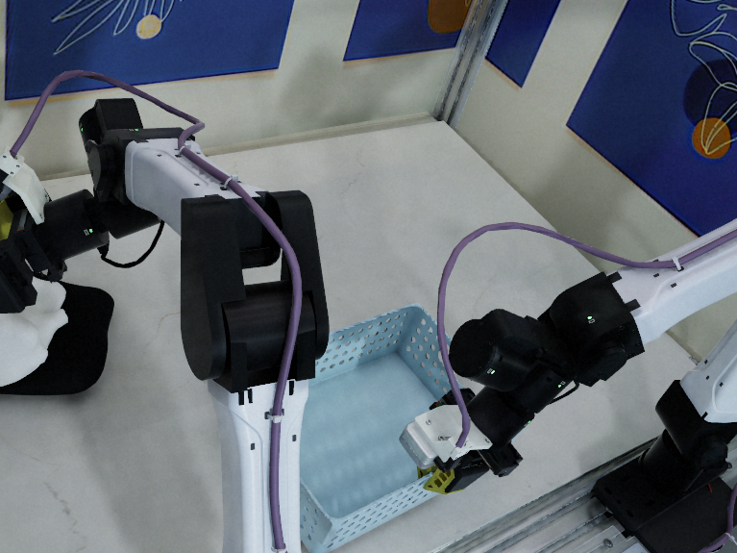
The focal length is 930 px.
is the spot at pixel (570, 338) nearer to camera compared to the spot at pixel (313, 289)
No.
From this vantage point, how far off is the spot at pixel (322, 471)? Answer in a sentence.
The spot at pixel (322, 471) sits 40.7 inches from the camera.
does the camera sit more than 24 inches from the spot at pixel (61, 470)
Yes.
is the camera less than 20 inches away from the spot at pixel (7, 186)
No.
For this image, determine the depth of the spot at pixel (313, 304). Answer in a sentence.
The camera depth at the spot at pixel (313, 304) is 25.9 inches.
